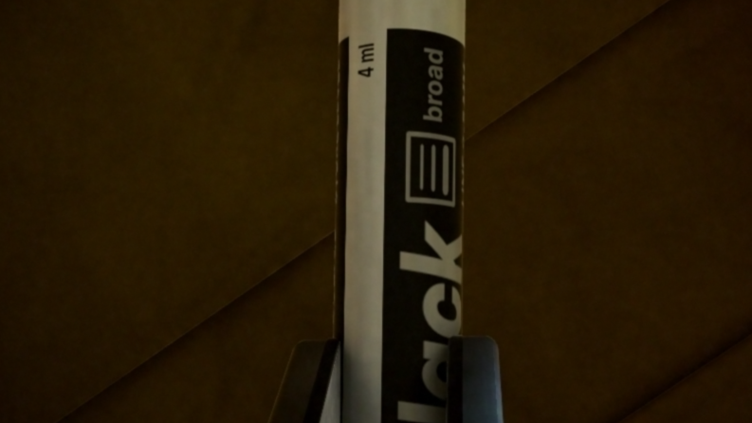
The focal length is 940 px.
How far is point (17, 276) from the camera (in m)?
0.246
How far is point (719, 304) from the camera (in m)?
0.255
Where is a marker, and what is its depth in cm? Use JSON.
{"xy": [423, 278], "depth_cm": 12.2}
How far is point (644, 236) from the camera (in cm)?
25.2
